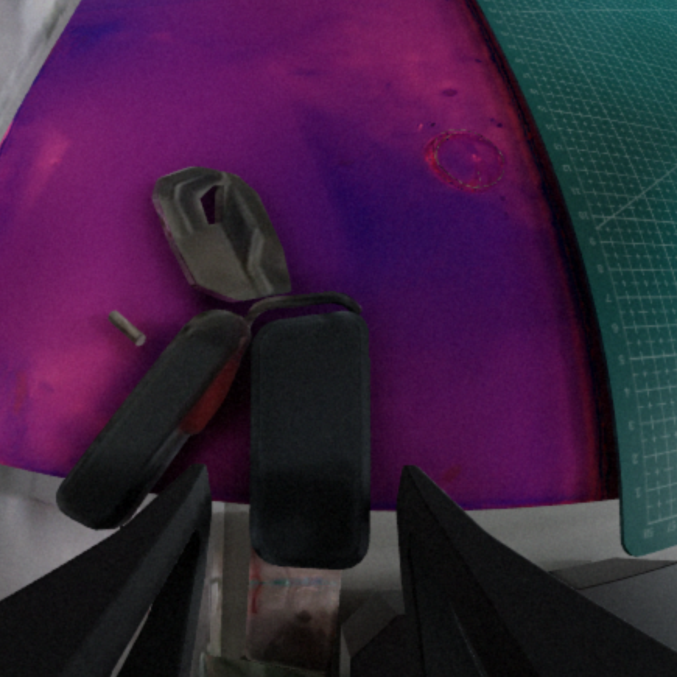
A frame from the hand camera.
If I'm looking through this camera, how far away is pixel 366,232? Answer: approx. 15.0 cm
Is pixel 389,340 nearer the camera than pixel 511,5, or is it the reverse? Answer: pixel 389,340
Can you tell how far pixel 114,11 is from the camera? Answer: approx. 19.0 cm
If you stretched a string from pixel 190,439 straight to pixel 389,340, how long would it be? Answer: approx. 6.2 cm
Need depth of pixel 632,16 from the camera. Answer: approx. 20.7 cm
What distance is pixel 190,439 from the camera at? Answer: approx. 12.8 cm
